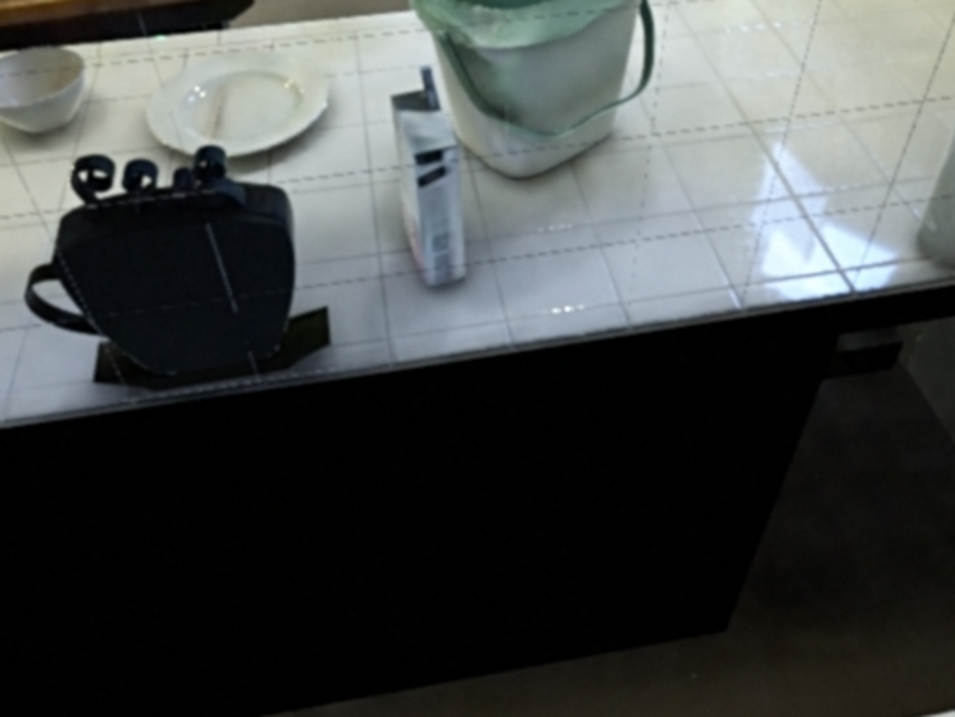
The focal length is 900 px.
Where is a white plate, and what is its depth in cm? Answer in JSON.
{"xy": [264, 99], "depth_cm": 109.4}
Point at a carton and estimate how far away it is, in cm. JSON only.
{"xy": [424, 116], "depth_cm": 79.4}
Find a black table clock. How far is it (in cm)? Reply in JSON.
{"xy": [132, 257], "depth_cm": 67.6}
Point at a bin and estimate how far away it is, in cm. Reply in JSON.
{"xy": [561, 90], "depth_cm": 93.1}
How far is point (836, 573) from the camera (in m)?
1.621
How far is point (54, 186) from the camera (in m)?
0.995
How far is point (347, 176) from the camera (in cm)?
99.9
